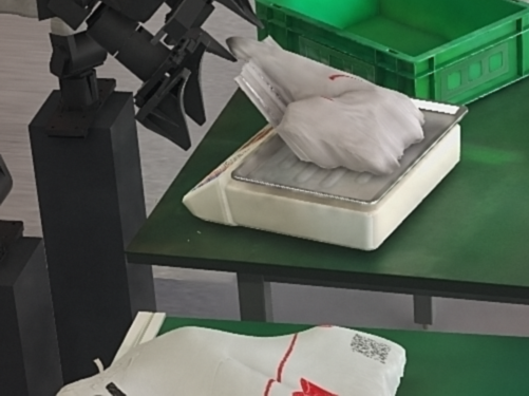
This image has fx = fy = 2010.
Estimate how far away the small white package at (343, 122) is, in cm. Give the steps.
Physical size: about 26.8 cm
Endpoints: (236, 76), (404, 149)
Size in pixels = sqrt((404 - 236)^2 + (149 - 76)^2) = 183 px
Depth = focal length * physical size / size in pixels = 2010 * 26.8 / 183 = 294.4 cm
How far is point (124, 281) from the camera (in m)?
3.399
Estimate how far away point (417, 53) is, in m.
3.450
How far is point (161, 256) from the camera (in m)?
2.886
